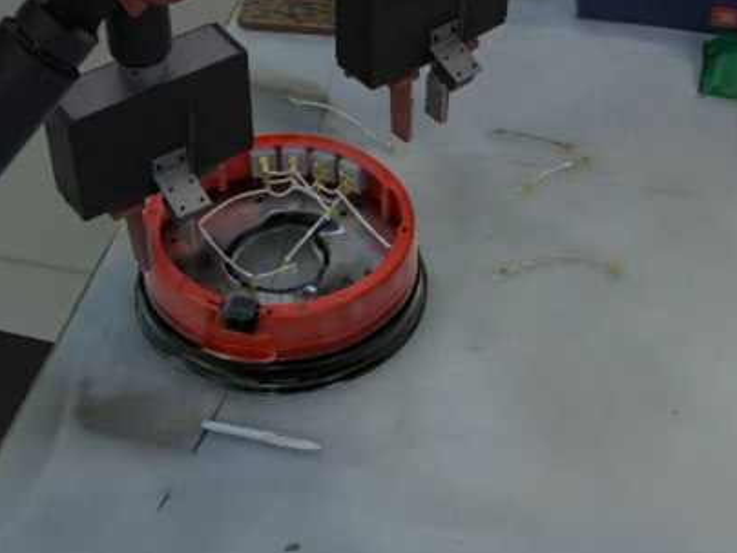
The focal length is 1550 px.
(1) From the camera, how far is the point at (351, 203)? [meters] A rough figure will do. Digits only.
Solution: 1.3
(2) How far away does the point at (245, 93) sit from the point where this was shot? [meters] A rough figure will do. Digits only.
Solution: 1.1
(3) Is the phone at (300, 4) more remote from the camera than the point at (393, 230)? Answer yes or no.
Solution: Yes
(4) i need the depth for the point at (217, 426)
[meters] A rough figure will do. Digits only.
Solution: 1.2
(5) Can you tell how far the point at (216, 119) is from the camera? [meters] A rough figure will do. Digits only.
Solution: 1.1
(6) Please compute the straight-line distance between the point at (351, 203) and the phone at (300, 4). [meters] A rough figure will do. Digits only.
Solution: 0.3
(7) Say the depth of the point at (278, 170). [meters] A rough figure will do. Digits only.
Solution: 1.3
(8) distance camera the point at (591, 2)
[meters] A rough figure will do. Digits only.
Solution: 1.5
